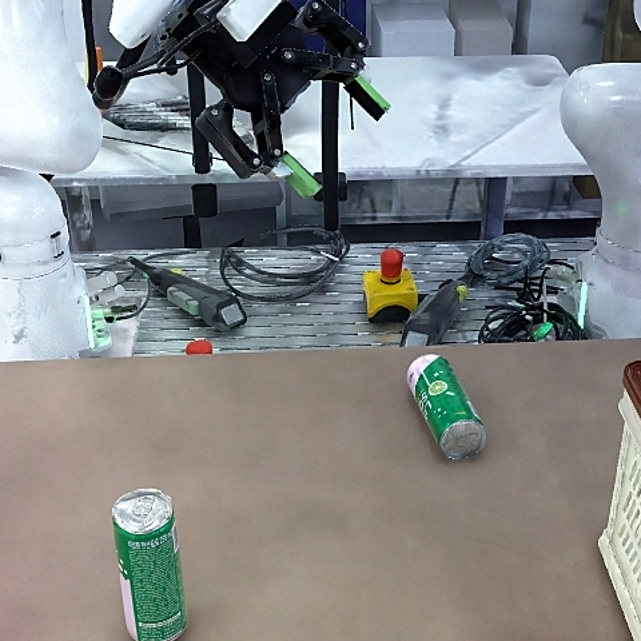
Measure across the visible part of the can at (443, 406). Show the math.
Real size ≈ 5.1 cm
Opposite edges: (424, 416), (467, 395)
Apparent size = √((467 − 424)² + (416 − 395)²) = 48 px
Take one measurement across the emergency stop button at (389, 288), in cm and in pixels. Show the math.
Real size ≈ 8.4 cm
Opposite edges: (364, 304), (412, 275)
Apparent size = √((412 − 364)² + (304 − 275)²) = 56 px
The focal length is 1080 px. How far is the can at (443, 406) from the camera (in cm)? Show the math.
Distance = focal length × real size / apparent size = 1080 × 5.1 / 48 = 114.8 cm
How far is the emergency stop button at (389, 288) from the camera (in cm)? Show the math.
Distance = focal length × real size / apparent size = 1080 × 8.4 / 56 = 162.0 cm
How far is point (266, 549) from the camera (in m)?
1.028
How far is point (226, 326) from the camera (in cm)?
156.9
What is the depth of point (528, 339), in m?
1.505
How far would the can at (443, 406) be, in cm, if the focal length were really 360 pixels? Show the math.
Distance = focal length × real size / apparent size = 360 × 5.1 / 48 = 38.2 cm
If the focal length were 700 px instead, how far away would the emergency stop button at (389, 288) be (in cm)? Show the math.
Distance = focal length × real size / apparent size = 700 × 8.4 / 56 = 105.0 cm
